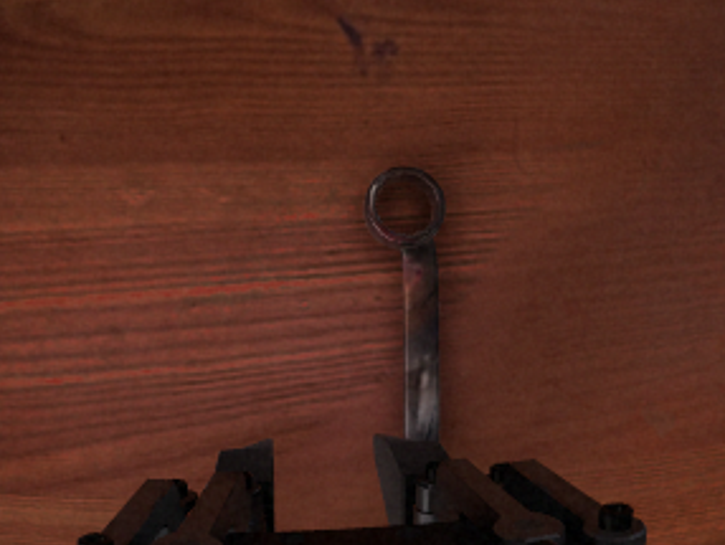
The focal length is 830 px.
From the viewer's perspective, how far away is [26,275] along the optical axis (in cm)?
28.5

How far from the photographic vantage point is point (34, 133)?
0.940 ft

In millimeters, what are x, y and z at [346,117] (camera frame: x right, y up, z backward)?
(-6, 56, -298)

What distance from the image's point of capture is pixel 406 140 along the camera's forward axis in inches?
11.78

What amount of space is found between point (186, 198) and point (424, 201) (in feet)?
0.28

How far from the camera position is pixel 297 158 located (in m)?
0.29

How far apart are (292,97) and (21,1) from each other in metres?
0.11

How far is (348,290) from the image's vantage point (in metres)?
0.30

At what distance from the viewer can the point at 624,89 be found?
30.8cm

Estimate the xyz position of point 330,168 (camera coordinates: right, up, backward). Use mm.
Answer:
(-11, 37, -296)

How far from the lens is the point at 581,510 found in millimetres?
128

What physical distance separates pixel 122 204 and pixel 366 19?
0.370ft

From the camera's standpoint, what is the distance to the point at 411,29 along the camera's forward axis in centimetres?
30.1

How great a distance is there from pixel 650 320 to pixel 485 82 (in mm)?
110

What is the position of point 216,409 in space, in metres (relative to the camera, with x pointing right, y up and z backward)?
(-0.051, -0.049, -0.290)

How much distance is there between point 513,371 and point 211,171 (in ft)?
0.43

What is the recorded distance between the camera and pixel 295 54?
29.7cm
